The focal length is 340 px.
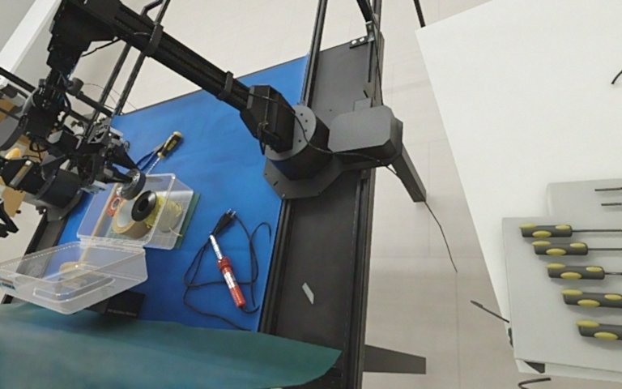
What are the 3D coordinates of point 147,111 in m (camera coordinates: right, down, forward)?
(-0.568, -0.289, 1.189)

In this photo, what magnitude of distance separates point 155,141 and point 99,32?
68.4 centimetres

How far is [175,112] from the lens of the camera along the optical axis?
1.094 m

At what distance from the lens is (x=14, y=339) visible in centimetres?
42.3

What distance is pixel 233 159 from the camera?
0.854m

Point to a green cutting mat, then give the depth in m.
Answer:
[194,196], 0.861 m

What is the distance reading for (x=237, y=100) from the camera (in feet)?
1.786

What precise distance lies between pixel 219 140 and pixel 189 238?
0.274m

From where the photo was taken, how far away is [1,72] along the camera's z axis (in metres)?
1.113

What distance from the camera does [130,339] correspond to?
2.018 feet

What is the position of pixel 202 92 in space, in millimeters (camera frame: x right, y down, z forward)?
(-337, -316, 1063)

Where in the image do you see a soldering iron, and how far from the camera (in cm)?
[222, 262], 69.2 cm

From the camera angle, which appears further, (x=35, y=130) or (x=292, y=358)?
(x=35, y=130)

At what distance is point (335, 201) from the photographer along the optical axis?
2.151ft

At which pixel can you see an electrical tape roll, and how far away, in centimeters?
(133, 190), 78.3 centimeters

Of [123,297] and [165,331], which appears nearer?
[165,331]

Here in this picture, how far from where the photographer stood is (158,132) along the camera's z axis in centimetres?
109.2

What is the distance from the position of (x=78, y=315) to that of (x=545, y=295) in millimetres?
965

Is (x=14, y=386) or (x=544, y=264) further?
(x=544, y=264)

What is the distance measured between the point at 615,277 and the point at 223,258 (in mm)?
618
